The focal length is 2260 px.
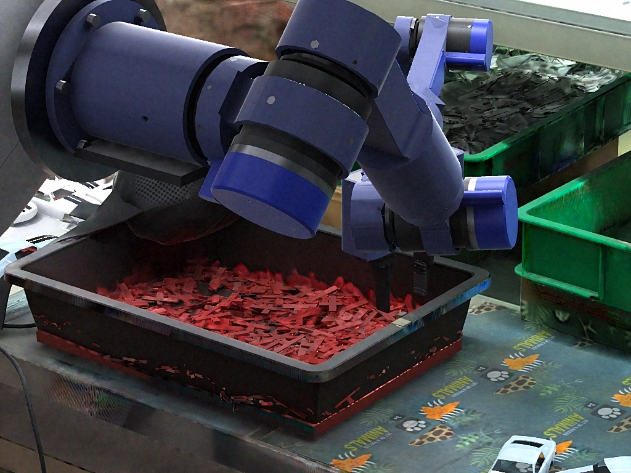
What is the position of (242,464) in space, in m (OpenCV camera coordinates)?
(-0.075, 0.233, 2.311)

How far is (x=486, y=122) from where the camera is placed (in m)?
2.730

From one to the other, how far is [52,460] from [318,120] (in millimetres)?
1209

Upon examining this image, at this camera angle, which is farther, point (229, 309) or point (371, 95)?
point (229, 309)

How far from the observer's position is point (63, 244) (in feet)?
8.339

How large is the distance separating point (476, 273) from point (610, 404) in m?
0.210

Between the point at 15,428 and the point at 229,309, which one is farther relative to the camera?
the point at 15,428

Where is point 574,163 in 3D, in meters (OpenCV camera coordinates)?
(0.326, -0.092, 2.849)

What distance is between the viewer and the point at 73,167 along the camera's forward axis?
5.857 feet

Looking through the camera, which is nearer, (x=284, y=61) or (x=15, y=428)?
(x=284, y=61)

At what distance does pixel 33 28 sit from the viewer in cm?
172.5

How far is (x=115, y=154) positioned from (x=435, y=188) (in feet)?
0.946

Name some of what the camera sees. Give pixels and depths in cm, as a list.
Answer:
- dark grey cable (11, 358): 246.1 cm

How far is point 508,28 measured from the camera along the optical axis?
2491 millimetres

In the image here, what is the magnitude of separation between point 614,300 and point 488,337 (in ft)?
0.525

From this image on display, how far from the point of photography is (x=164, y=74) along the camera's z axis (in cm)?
169.4

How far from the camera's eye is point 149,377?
2414mm

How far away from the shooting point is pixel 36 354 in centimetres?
249.5
